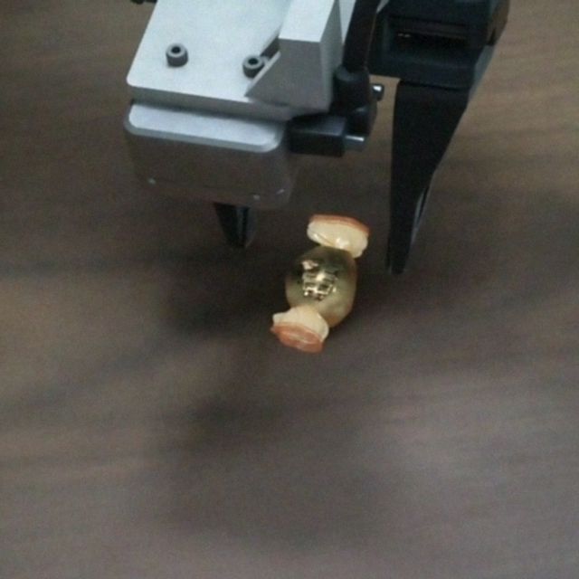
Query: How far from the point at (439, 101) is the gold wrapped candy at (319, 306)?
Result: Roughly 85 mm
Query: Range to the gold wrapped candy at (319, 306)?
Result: Roughly 613 mm
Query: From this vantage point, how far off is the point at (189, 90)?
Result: Roughly 509 mm
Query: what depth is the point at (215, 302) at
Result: Roughly 636 mm
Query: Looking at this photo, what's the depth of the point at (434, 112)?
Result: Roughly 560 mm
